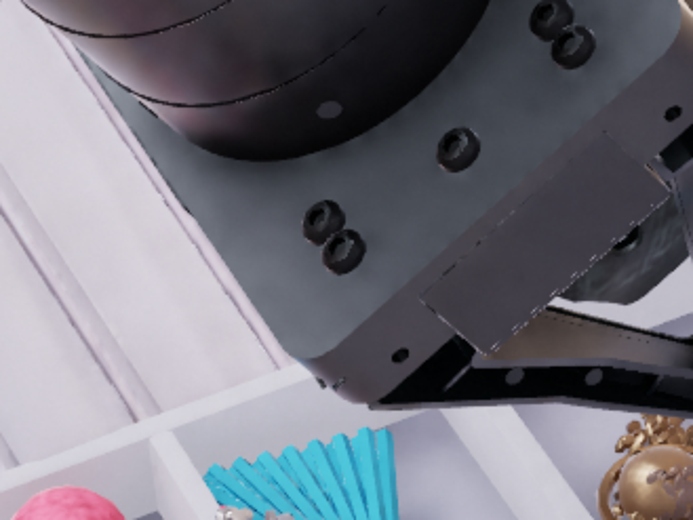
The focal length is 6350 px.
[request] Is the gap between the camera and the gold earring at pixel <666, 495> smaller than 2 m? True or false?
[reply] true
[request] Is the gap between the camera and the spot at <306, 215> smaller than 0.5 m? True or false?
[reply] false
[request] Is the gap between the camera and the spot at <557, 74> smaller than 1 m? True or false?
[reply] true
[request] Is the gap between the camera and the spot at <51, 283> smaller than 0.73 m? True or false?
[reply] false
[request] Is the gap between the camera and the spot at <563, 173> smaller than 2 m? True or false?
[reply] true
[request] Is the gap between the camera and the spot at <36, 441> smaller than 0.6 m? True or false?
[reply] false
